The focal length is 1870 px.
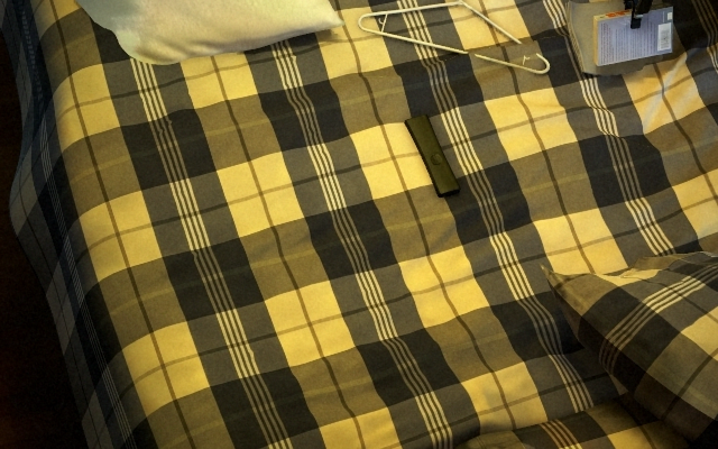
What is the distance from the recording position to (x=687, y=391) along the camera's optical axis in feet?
11.205

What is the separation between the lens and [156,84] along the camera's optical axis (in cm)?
385.9

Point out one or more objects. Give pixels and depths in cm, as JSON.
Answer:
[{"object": "long black case", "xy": [423, 133], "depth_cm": 389.1}, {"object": "grey book", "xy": [611, 47], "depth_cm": 392.5}, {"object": "white clothes hanger", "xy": [441, 5], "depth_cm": 404.4}]

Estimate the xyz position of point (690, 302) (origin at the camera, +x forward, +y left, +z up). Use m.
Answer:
(3.513, -0.622, -0.146)

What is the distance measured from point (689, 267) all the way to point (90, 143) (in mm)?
1218

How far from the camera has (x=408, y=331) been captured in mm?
3673

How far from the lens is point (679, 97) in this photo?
401.4 cm

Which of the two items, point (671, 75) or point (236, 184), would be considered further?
point (671, 75)

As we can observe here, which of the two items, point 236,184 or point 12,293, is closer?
point 236,184

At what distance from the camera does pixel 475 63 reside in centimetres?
399.2

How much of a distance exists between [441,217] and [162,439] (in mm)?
742

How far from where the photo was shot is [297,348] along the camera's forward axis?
360.0cm

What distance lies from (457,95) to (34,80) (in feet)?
3.011

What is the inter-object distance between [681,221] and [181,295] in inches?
41.36

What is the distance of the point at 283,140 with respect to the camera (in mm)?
3812

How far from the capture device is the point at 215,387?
11.578 feet

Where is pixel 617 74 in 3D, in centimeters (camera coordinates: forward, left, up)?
(402.5, -55.6, 32.2)

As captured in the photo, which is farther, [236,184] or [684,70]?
[684,70]
